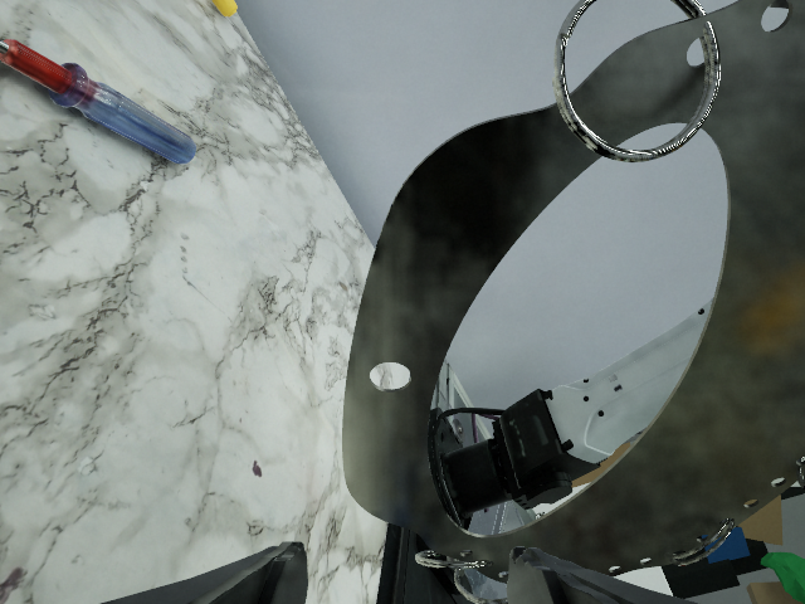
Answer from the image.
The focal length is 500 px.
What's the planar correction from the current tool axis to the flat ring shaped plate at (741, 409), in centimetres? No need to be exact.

right by 7 centimeters, up by 2 centimeters

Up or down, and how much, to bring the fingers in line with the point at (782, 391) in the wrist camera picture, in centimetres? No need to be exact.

up by 3 centimeters

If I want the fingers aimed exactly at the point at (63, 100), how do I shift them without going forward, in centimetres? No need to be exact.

left by 18 centimeters, up by 8 centimeters

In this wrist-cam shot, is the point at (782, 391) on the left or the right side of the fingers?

right

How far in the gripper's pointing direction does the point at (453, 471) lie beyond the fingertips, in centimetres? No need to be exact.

32 centimeters

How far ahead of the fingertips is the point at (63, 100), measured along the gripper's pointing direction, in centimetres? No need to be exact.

21 centimeters

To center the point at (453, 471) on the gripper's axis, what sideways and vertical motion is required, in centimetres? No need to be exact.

right by 5 centimeters, down by 26 centimeters

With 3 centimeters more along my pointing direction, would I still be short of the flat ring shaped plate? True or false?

false

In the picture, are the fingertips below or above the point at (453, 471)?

below

